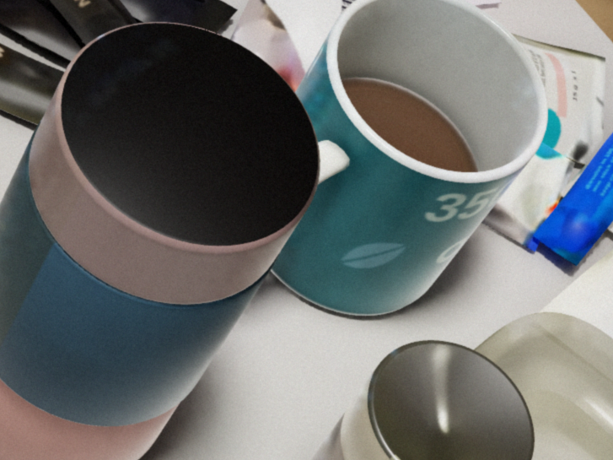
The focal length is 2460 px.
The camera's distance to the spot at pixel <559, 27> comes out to 0.999 meters.
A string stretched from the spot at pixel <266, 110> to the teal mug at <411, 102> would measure 0.172 meters.
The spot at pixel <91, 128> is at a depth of 0.694 meters.
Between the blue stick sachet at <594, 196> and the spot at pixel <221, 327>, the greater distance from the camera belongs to the blue stick sachet at <594, 196>.
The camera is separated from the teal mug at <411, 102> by 0.885 meters.
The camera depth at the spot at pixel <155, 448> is 0.819 meters.
